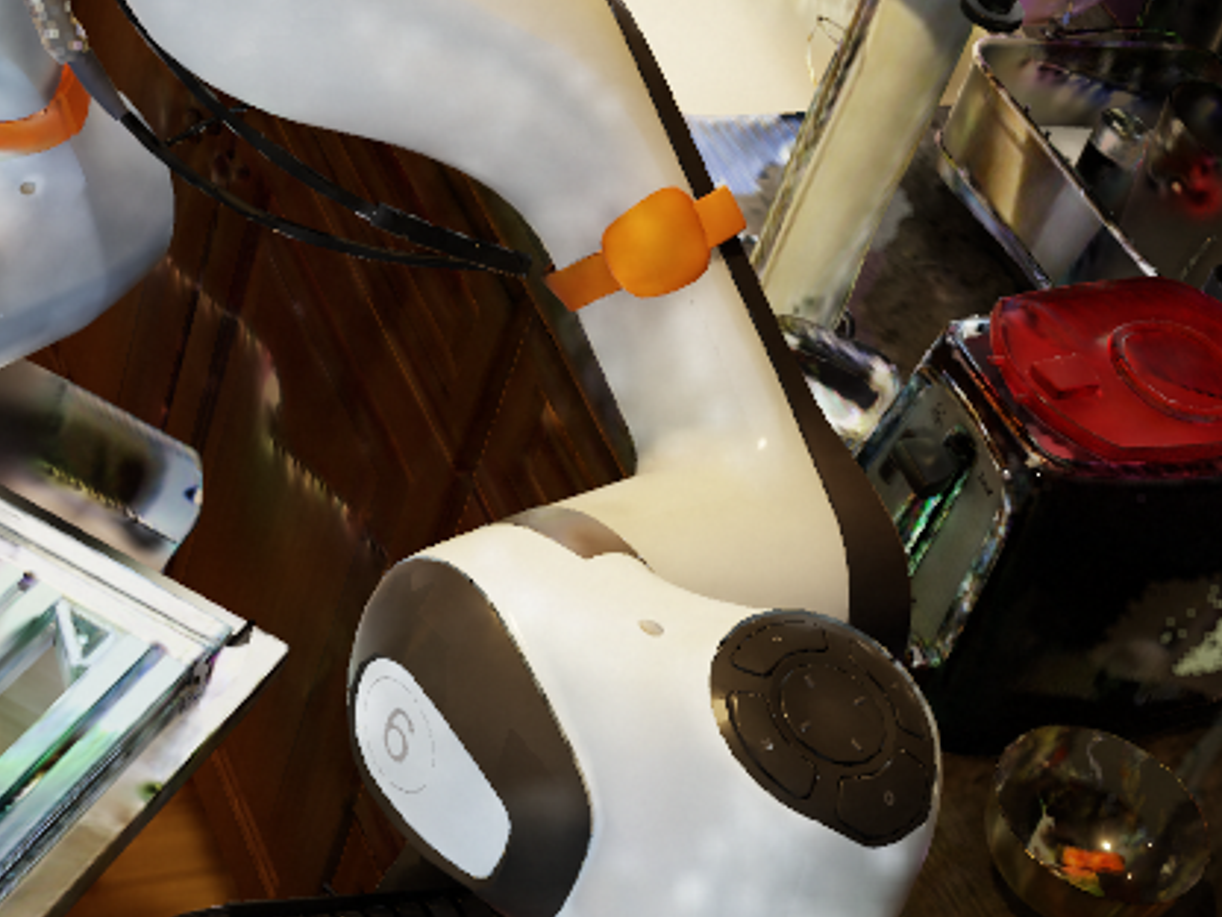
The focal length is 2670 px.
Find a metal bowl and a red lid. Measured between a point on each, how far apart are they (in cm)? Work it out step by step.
Metal bowl: pixel (1170, 853), depth: about 142.7 cm
Red lid: pixel (1185, 383), depth: about 146.2 cm
Offset in the image plane: about 25.4 cm
Depth offset = 146.2 - 142.7 = 3.5 cm
Distance = sqrt(offset in the image plane^2 + depth offset^2) = sqrt(25.4^2 + 3.5^2) = 25.6 cm
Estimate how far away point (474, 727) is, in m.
0.719
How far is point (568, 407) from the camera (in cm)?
166.7
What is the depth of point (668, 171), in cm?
80.1
